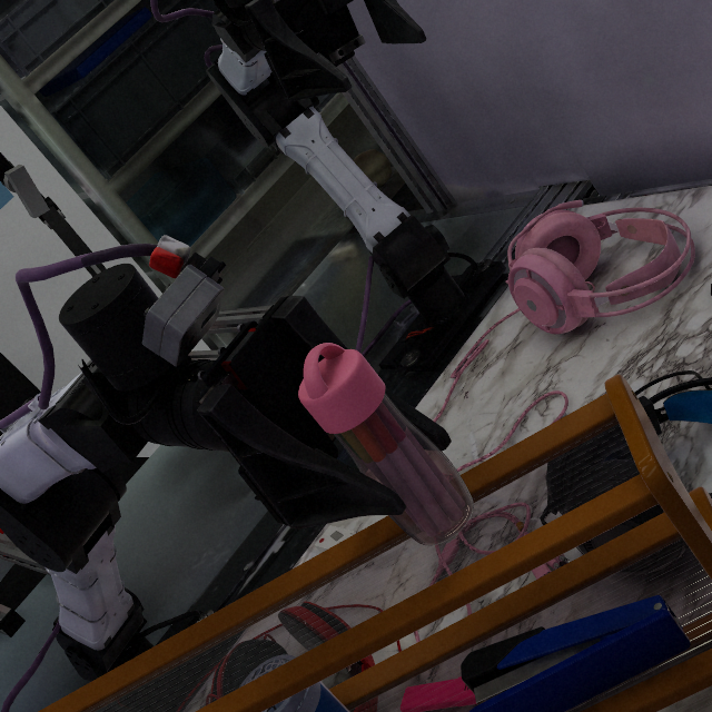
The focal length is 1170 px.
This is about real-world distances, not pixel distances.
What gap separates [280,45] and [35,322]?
1.577 ft

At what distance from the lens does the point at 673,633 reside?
703mm

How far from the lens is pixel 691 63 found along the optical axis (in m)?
1.398

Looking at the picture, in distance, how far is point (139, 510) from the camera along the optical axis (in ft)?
5.633

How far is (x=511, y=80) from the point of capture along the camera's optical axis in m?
1.617

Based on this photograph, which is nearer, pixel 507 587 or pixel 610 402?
pixel 610 402

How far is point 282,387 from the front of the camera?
0.690 metres

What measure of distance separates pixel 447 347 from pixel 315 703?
0.782 meters

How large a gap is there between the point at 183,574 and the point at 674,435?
67.3 cm

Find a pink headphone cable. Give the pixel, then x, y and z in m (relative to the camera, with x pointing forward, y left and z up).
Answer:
(460, 372), at (1.458, -0.129, -0.020)

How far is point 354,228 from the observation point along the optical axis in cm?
207.4

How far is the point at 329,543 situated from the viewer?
1315mm

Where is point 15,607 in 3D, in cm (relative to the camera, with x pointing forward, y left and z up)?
(243.3, 70.8, -52.3)

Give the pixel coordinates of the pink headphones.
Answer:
[559,276]

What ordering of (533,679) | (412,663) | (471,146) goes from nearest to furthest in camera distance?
1. (533,679)
2. (412,663)
3. (471,146)

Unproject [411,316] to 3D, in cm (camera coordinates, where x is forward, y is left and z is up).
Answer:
(166.6, -7.8, 5.6)

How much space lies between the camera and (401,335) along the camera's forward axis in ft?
5.402

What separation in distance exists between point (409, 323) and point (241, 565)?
0.440 meters

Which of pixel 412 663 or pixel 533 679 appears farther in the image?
pixel 412 663
